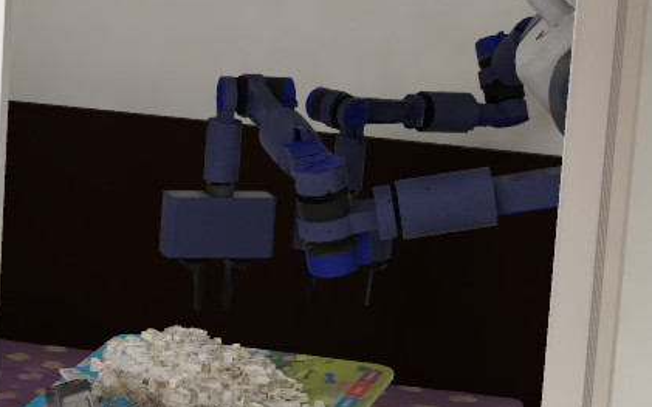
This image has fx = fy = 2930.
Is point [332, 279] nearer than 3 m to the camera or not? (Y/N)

N

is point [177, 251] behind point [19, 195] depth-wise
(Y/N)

N

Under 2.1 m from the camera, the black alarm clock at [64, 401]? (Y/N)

N

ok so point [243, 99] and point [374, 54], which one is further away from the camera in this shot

point [374, 54]

